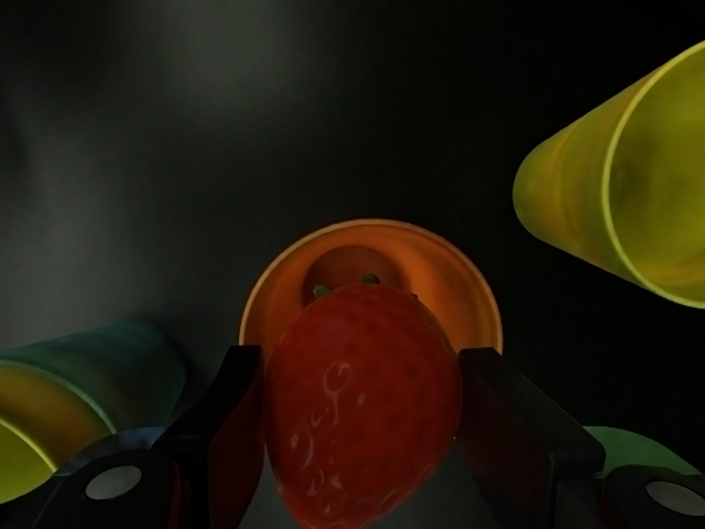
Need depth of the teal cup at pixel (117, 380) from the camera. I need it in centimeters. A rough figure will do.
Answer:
14 cm
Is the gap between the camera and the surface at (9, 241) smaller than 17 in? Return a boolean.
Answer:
True
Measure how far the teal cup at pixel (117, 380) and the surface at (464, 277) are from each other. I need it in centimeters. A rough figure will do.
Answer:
13 cm
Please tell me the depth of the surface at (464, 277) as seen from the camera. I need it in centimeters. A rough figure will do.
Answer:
12 cm
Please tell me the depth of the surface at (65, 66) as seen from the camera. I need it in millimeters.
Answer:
180 mm
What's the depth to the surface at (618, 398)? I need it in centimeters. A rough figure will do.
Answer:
22 cm
